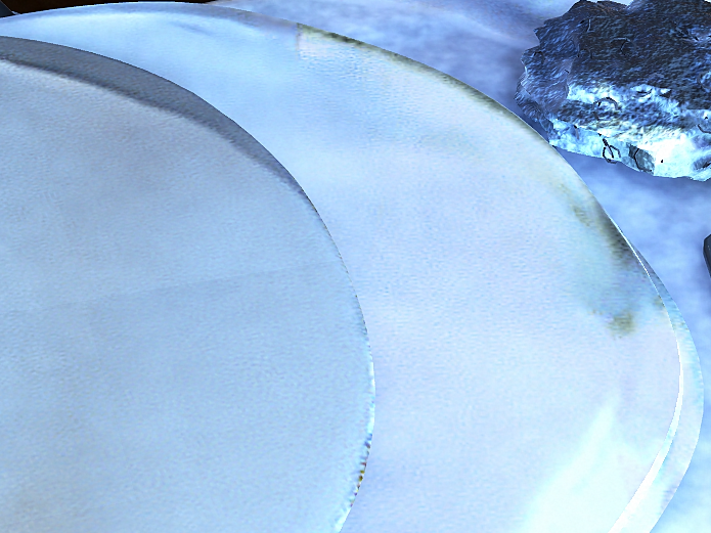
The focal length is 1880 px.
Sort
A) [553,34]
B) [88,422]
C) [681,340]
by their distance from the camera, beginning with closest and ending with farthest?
[88,422] < [681,340] < [553,34]

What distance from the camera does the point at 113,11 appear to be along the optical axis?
0.784 metres

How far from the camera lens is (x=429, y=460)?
0.596 m

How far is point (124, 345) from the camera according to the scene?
629 millimetres

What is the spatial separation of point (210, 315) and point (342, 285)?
0.048 meters

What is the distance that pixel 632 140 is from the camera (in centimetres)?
71.6

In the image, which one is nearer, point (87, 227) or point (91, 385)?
point (91, 385)

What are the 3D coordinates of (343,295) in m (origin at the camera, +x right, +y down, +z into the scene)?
(-0.004, 0.010, 0.652)

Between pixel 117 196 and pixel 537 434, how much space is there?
0.608 ft

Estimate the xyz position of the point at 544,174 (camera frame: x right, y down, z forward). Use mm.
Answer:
(71, -34, 706)

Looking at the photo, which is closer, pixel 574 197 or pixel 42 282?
pixel 42 282

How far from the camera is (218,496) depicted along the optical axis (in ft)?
1.900

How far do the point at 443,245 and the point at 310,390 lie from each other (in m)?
0.090

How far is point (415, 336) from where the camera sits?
0.639m

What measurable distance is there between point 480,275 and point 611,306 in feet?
0.154

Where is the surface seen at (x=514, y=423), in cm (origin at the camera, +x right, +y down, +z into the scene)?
(5.1, 5.0, 60.8)

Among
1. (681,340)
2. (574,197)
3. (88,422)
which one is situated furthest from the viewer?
(574,197)

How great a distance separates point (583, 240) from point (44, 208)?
19.5 centimetres

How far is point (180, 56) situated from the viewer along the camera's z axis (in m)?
0.759

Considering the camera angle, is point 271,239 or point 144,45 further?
point 144,45

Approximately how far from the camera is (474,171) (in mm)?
707

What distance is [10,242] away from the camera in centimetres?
66.6

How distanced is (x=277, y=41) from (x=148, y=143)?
86mm
